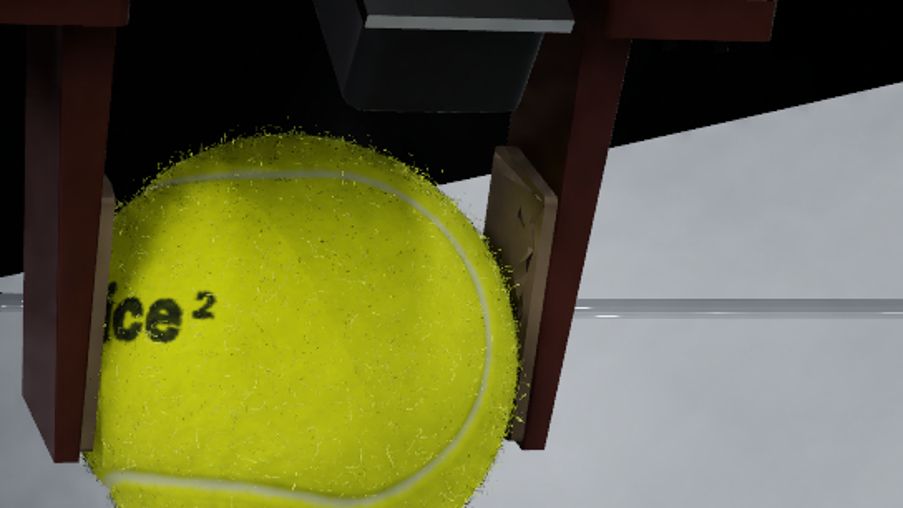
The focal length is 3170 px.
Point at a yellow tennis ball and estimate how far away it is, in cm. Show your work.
Location: (296, 299)
Endpoints: (103, 334), (522, 394)
Span in the image = √((522 - 103)² + (394 - 334)²) = 423 px
Real span ≈ 6.0 cm
Depth = focal length × real span / span in the image = 3170 × 6.0 / 423 = 45.0 cm
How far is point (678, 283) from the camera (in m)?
0.671
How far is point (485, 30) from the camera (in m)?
0.393
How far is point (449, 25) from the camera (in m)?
0.389
